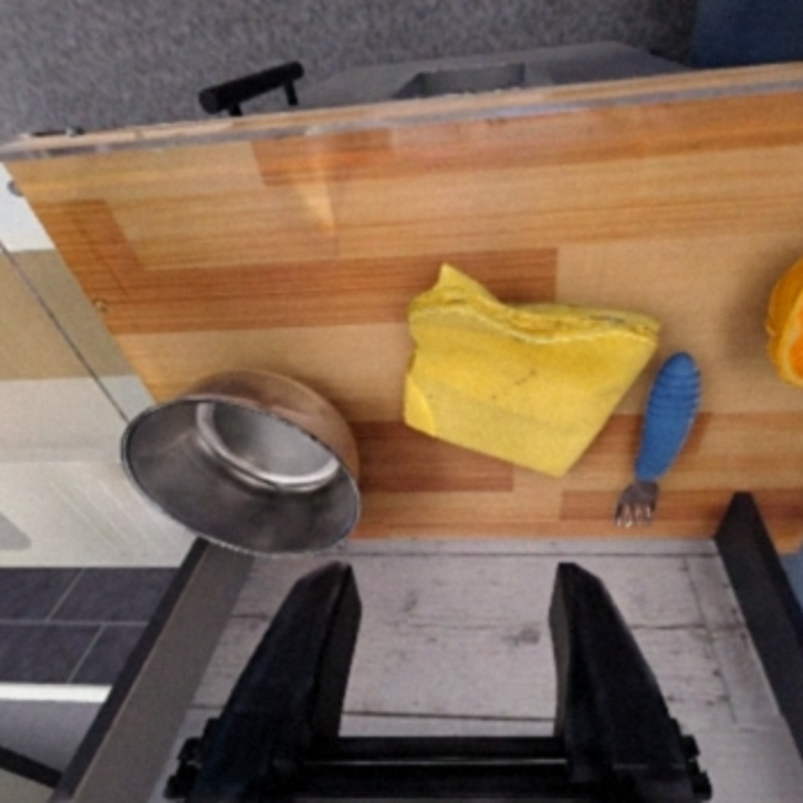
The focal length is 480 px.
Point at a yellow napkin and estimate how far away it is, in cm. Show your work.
Location: (474, 351)
Opposite edges: (414, 348), (619, 399)
Span in pixels = √((619 − 414)² + (399 − 348)²) = 211 px
Actual span ≈ 10.6 cm
Depth = focal length × actual span / span in pixels = 480 × 10.6 / 211 = 24.1 cm
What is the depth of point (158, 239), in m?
0.212
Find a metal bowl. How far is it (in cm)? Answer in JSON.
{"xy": [220, 481], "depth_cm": 30.2}
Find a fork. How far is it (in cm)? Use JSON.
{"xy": [682, 378], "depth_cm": 23.1}
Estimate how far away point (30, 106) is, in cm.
69.2
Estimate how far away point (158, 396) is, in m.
0.273
